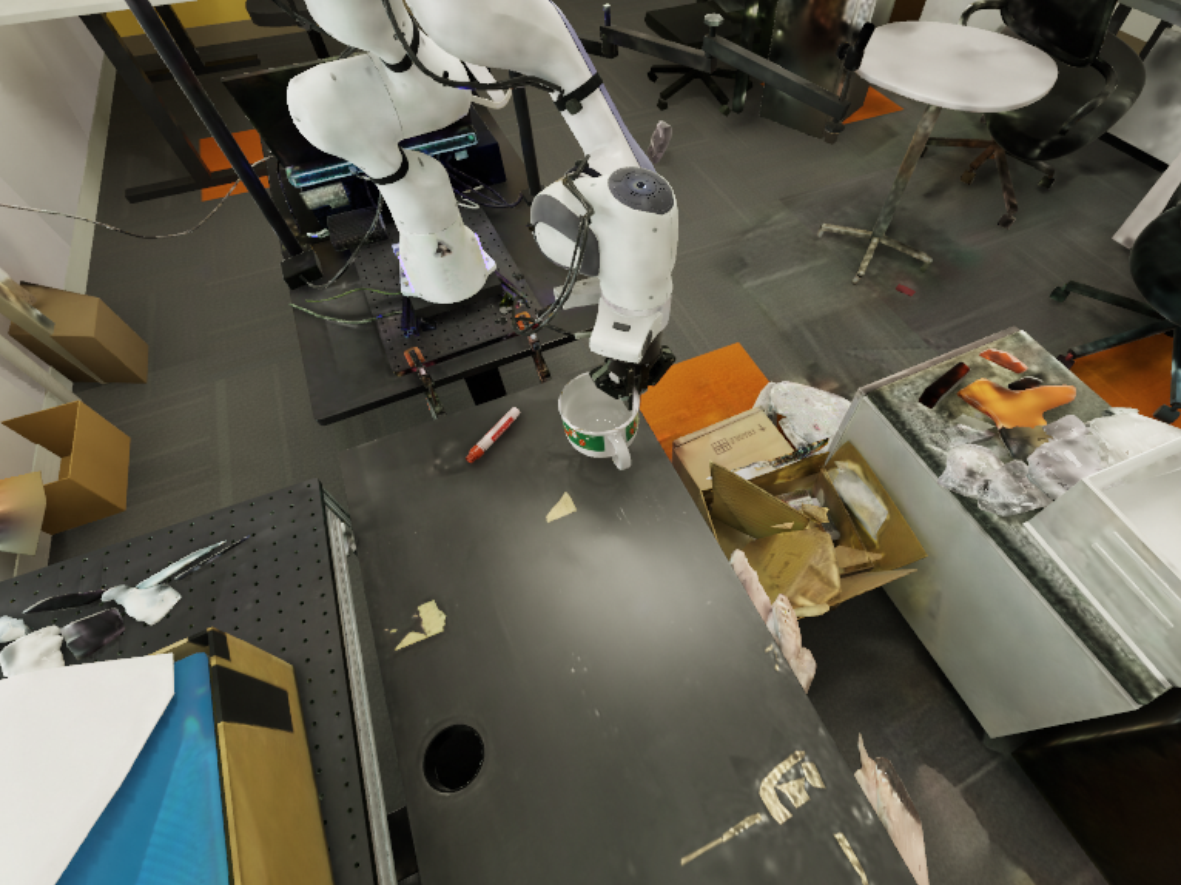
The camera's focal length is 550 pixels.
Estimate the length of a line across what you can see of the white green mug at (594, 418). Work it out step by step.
Real span ≈ 11.9 cm
Edge pixels: (558, 409), (636, 430)
Span in pixels = √((636 - 558)² + (430 - 409)²) = 81 px
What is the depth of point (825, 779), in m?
0.67
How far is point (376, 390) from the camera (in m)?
1.00
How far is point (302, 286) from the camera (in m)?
1.16
